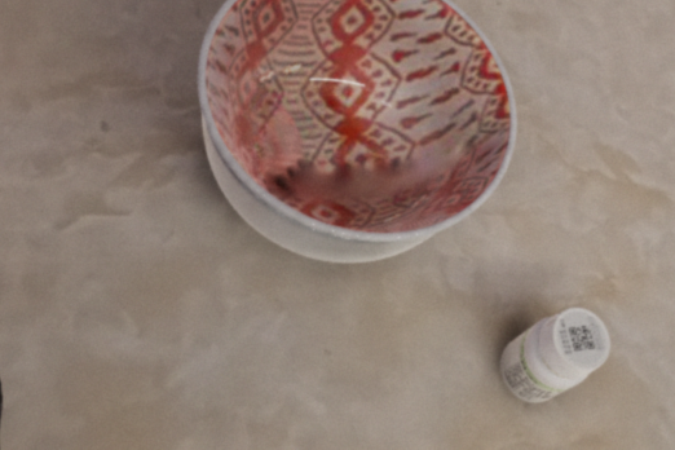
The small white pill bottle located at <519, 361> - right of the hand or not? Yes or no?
Yes.
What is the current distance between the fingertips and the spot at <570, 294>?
320mm.
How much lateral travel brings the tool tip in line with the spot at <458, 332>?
4mm to the right.
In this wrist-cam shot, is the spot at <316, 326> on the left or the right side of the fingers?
Left.
